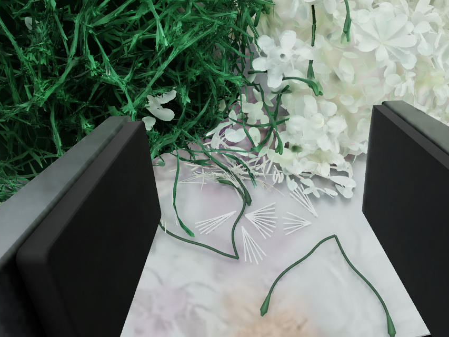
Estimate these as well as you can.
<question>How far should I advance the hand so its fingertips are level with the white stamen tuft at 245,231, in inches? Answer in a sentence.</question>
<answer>Only counting the approach direction, the white stamen tuft at 245,231 is forward of the fingertip plane by 4.9 inches.</answer>
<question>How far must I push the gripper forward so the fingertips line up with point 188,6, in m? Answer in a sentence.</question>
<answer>Counting only the direction the gripper points, point 188,6 is ahead of the jaw tips by 0.147 metres.</answer>
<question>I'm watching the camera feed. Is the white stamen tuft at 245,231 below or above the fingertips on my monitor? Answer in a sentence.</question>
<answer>The white stamen tuft at 245,231 appears below the fingertips in the shot.</answer>
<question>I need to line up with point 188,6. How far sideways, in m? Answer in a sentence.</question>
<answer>The side offset from the fingertips to point 188,6 works out to 0.031 metres to the left.</answer>
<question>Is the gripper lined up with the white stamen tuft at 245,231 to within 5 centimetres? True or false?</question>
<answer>false</answer>
